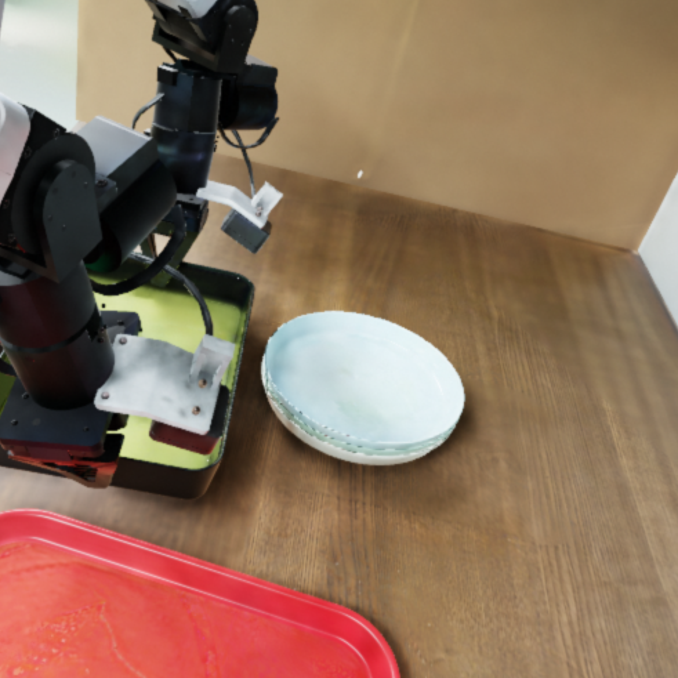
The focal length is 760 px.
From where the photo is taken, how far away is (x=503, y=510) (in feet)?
2.112

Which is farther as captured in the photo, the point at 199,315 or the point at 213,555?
the point at 199,315

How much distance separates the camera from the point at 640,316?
0.966 meters

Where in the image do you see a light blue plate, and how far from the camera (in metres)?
(319, 367), 0.707 metres

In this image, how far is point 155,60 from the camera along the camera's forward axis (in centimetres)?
99.5

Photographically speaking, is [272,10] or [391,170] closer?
[272,10]

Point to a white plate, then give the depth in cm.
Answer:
[367,457], 62.4 cm

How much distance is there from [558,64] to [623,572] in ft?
2.130

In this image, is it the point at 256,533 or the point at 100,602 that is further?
the point at 256,533

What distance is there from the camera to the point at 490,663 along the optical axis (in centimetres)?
52.5

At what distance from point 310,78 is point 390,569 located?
0.678m

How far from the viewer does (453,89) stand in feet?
3.296

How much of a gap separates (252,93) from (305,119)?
1.063 ft

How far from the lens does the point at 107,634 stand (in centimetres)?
47.0

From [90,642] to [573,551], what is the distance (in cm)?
38.1

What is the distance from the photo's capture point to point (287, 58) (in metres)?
0.989

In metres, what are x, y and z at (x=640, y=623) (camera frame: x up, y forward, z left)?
(-0.215, 0.584, -0.227)

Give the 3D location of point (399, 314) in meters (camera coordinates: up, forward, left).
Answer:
(0.027, 0.844, -0.067)

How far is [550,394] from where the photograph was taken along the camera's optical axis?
2.595 ft
